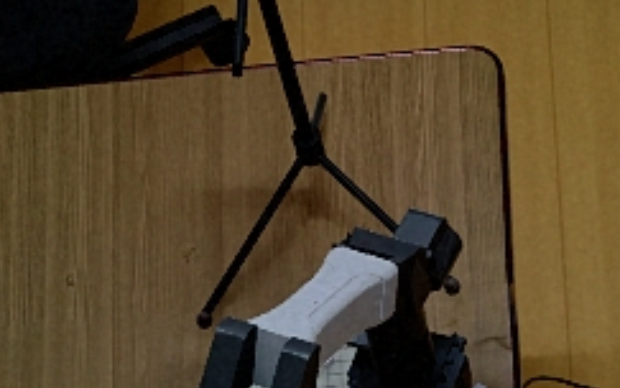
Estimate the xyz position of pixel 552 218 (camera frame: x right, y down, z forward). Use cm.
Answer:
(28.4, 2.8, 536.2)

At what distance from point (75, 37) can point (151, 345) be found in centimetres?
67.0

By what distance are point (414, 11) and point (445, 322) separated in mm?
1223

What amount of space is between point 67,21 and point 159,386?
2.418 feet

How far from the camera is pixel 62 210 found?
4.549m

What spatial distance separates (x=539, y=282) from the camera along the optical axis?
531.3cm

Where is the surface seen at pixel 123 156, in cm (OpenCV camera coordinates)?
(-18.6, -3.7, 457.5)

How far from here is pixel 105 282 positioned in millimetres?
4491

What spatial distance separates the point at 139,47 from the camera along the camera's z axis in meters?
5.472

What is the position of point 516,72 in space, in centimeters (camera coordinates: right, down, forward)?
(24.8, -14.5, 549.1)

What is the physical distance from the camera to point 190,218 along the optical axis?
4.518 meters

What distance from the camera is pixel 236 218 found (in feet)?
14.792

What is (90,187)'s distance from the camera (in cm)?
456.0

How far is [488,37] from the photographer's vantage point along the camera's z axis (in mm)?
5529

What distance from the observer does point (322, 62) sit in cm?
460.1

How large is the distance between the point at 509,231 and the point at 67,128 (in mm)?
477
